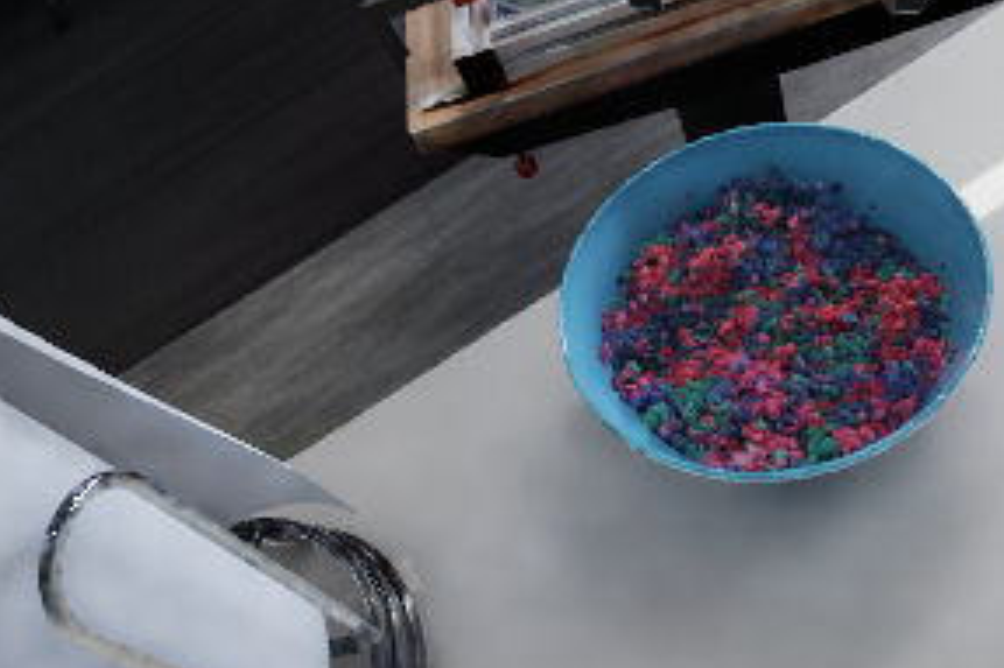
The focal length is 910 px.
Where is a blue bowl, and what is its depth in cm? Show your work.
Location: (967, 264)
Edge pixels: (559, 302), (992, 302)
Size in pixels = 992 − 559 = 433 px
Physical size ≈ 17.6 cm
Depth = focal length × physical size / size in pixels = 910 × 17.6 / 433 = 37.0 cm
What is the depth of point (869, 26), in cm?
81.1
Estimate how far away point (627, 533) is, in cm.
40.2
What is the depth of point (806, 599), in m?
0.363
